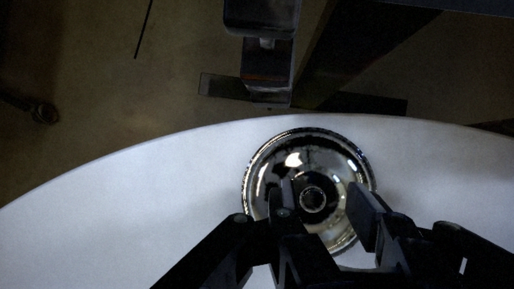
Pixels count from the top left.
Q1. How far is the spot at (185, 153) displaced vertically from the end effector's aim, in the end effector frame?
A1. Up by 1.3 cm.

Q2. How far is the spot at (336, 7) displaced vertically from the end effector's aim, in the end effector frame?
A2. Up by 12.5 cm.

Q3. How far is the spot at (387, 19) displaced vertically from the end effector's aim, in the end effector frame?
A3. Up by 11.5 cm.

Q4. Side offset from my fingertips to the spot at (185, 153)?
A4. Left by 8.8 cm.

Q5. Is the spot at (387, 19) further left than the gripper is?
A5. No.

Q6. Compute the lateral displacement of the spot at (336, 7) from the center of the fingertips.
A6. Right by 3.2 cm.

